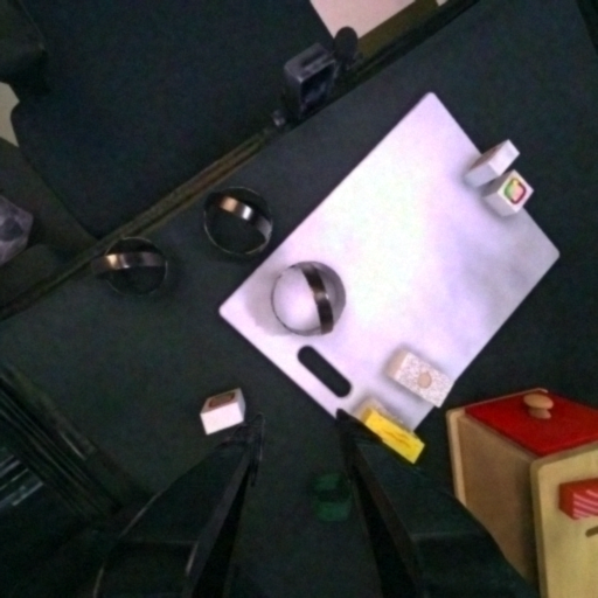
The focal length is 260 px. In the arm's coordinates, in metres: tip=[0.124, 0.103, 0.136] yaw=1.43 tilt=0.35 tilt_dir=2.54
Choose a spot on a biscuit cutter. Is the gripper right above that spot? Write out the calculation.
Biscuit cutter: at (238, 208)
Going straight down, the gripper lands at: (277, 347)
Gap right in the image ≈ -0.036 m
Gap up in the image ≈ 0.129 m
Image right, in the arm's axes = (cos(yaw), sin(yaw)) = (cos(1.43), sin(1.43)) = (0.140, 0.990)
Image up, in the arm's axes = (-sin(yaw), cos(yaw)) = (-0.990, 0.140)
Move = gap right × image right + gap up × image up = -0.036 × (0.140, 0.990) + 0.129 × (-0.990, 0.140) = (-0.133, -0.018) m
Goal = tip + move = (0.124, 0.103) + (-0.133, -0.018) = (-0.009, 0.085) m
Distance to move = √((-0.133)² + (-0.018)²) = 0.134 m
Lined up (within 0.02 m)? 0.134 ≥ 0.02, so no
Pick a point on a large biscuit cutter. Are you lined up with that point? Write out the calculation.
Large biscuit cutter: at (336, 313)
Going straight down, the gripper lands at: (277, 347)
Gap right in the image ≈ 0.062 m
Gap up in the image ≈ 0.039 m
Image right, in the arm's axes = (cos(yaw), sin(yaw)) = (cos(1.43), sin(1.43)) = (0.140, 0.990)
Image up, in the arm's axes = (-sin(yaw), cos(yaw)) = (-0.990, 0.140)
Move = gap right × image right + gap up × image up = 0.062 × (0.140, 0.990) + 0.039 × (-0.990, 0.140) = (-0.030, 0.067) m
Goal = tip + move = (0.124, 0.103) + (-0.030, 0.067) = (0.094, 0.170) m
Distance to move = √((-0.030)² + 0.067²) = 0.073 m
Lined up (within 0.02 m)? 0.073 ≥ 0.02, so no
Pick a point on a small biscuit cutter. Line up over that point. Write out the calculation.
Small biscuit cutter: at (110, 265)
Going straight down, the gripper lands at: (277, 347)
Gap right in the image ≈ -0.132 m
Gap up in the image ≈ 0.082 m
Image right, in the arm's axes = (cos(yaw), sin(yaw)) = (cos(1.43), sin(1.43)) = (0.140, 0.990)
Image up, in the arm's axes = (-sin(yaw), cos(yaw)) = (-0.990, 0.140)
Move = gap right × image right + gap up × image up = -0.132 × (0.140, 0.990) + 0.082 × (-0.990, 0.140) = (-0.100, -0.119) m
Goal = tip + move = (0.124, 0.103) + (-0.100, -0.119) = (0.024, -0.016) m
Distance to move = √((-0.100)² + (-0.119)²) = 0.155 m
Lined up before moving (within 0.02 m)? 0.155 ≥ 0.02, so no
